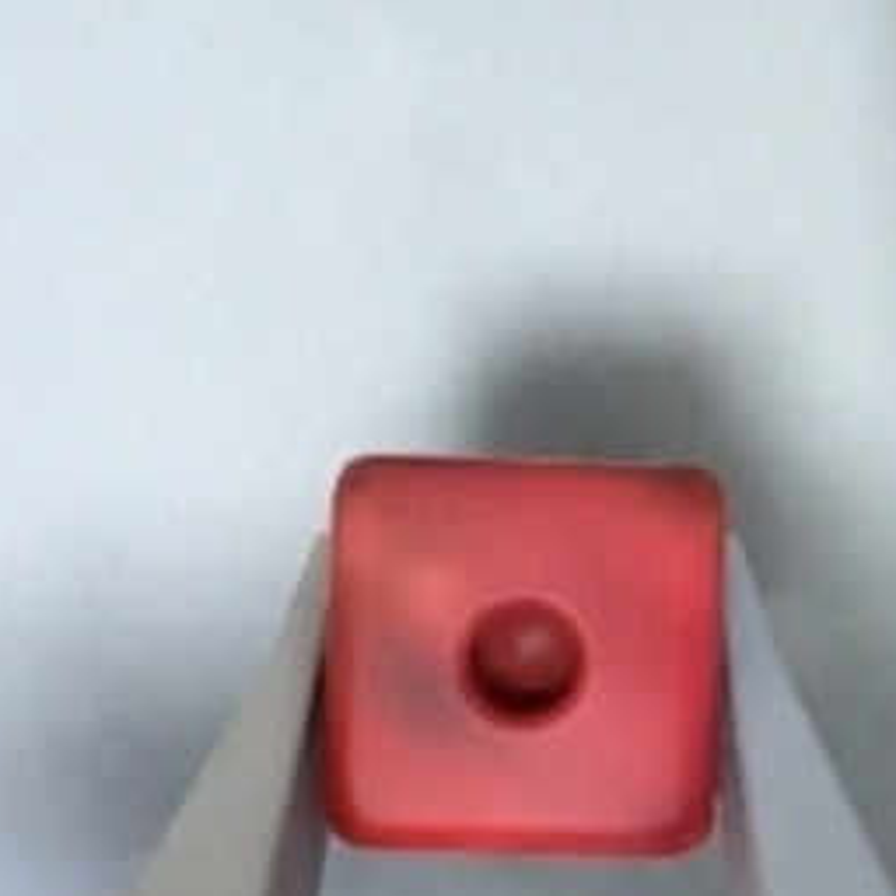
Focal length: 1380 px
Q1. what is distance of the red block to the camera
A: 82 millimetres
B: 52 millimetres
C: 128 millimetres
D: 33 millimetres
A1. C

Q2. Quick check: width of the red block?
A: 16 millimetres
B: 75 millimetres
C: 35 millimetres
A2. C

